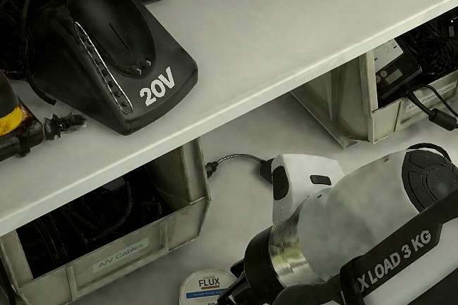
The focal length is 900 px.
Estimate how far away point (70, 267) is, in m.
0.835
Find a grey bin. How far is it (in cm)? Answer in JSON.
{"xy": [48, 289], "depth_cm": 83.9}
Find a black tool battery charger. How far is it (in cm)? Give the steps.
Position in the image: (114, 63)
Edge pixels: (50, 1), (157, 119)
Size in the image = sqrt((157 - 50)**2 + (119 - 1)**2) = 159 px
Actual size ~ 11.0 cm
Depth = focal length * actual size / size in the image = 900 * 11.0 / 159 = 62.3 cm
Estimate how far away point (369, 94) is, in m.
1.007
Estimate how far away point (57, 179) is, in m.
0.610
